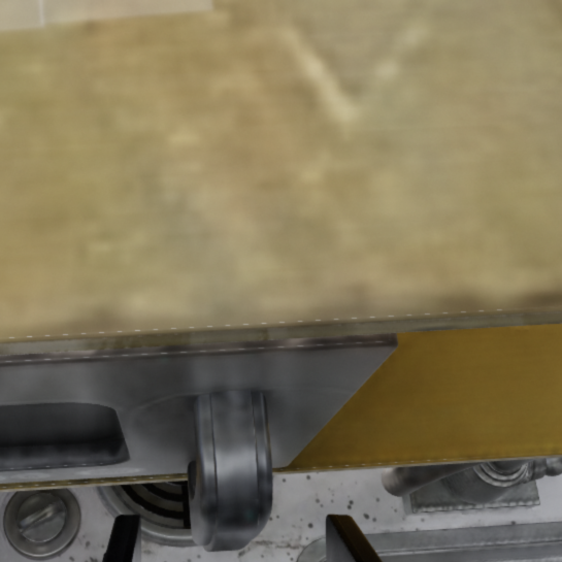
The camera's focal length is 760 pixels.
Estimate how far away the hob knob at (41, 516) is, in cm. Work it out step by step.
Actual size: about 3.4 cm
Opposite edges: (41, 492), (41, 544)
Size in the image = 544 - 492 = 52 px
Distance = focal length * actual size / size in the image = 760 * 3.4 / 52 = 49.7 cm
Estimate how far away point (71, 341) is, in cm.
13.6
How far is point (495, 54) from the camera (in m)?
0.154
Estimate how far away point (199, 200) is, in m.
0.143
